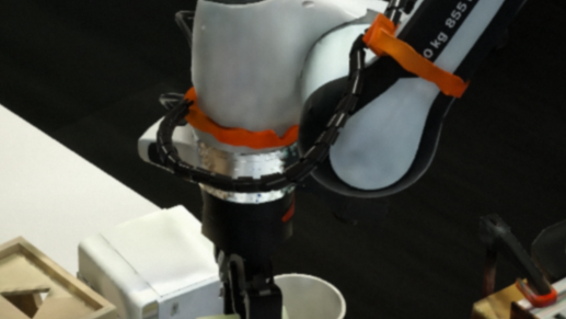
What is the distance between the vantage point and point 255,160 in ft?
4.783

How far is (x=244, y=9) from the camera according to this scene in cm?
139.4

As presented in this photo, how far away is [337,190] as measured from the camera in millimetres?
1387

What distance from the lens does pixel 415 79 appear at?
1.338 meters

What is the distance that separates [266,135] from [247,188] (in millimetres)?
139

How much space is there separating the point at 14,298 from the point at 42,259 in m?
0.070

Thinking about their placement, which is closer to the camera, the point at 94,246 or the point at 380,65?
the point at 380,65

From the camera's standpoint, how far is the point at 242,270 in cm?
152.7

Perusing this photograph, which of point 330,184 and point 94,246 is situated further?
point 94,246

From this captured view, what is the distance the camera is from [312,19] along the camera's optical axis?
1.421m

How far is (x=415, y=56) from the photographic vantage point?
4.353 feet

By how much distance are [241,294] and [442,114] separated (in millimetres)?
285

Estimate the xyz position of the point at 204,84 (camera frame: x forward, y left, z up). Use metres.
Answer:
(1.438, 0.060, 0.056)

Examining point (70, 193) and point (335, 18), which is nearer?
point (335, 18)

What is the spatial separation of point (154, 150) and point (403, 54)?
270 mm

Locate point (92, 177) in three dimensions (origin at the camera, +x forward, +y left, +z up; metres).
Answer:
(2.084, 0.209, -0.019)

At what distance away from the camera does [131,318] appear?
1694 mm

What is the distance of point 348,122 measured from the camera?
1346 millimetres

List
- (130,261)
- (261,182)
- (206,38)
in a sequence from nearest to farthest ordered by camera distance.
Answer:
(261,182), (206,38), (130,261)

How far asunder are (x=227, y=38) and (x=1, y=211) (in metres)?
0.685

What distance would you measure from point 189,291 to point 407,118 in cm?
41.1

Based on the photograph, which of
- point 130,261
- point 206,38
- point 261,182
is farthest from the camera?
point 130,261

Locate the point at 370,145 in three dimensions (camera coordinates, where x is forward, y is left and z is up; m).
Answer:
(1.348, -0.062, 0.010)
